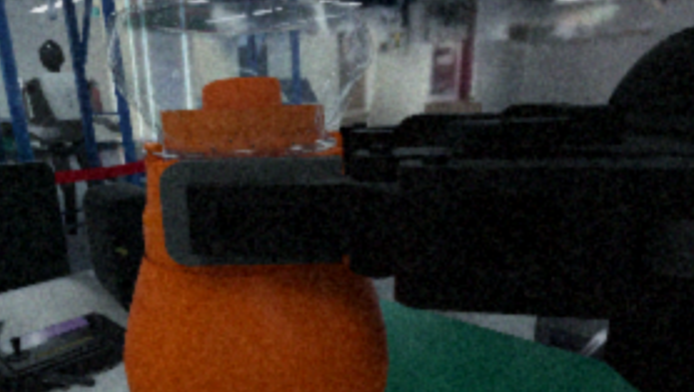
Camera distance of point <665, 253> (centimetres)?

The camera is 8.7 centimetres from point <665, 253>.

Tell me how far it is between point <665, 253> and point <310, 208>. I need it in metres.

Close to 0.059 metres.

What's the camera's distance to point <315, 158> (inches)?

Its depth is about 4.4 inches.

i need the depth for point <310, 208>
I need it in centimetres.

Somewhere near 10.6 centimetres.

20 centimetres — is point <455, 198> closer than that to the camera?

yes

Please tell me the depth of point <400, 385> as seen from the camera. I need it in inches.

I'd say 26.5 inches.

